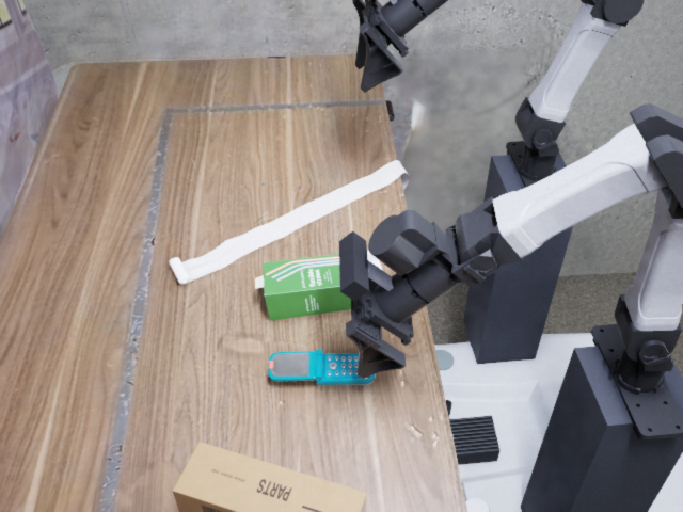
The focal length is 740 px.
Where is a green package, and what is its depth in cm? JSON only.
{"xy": [294, 296], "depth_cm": 114.0}
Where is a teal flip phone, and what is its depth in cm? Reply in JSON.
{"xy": [281, 367], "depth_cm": 107.1}
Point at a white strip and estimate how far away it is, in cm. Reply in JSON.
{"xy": [232, 248], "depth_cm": 128.7}
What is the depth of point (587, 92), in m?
1.937
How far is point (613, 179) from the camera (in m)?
0.798
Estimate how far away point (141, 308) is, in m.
1.185
